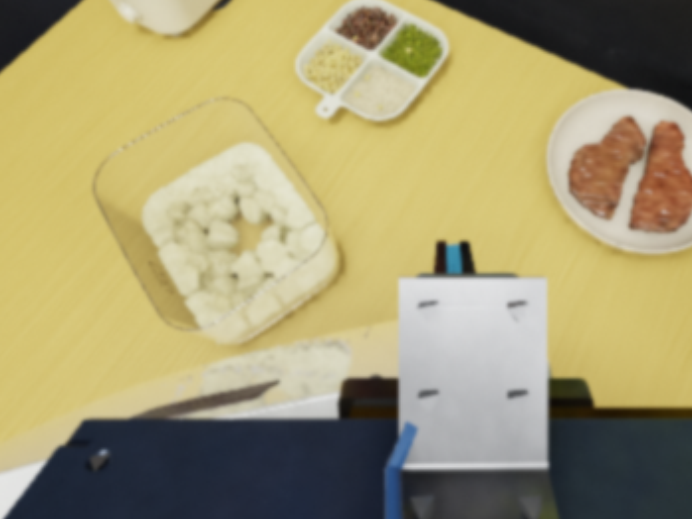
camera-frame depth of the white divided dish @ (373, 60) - 67.7 cm
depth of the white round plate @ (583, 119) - 62.0 cm
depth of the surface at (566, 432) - 10.9 cm
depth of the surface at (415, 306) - 10.1 cm
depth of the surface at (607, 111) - 61.8 cm
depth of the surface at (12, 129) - 74.0 cm
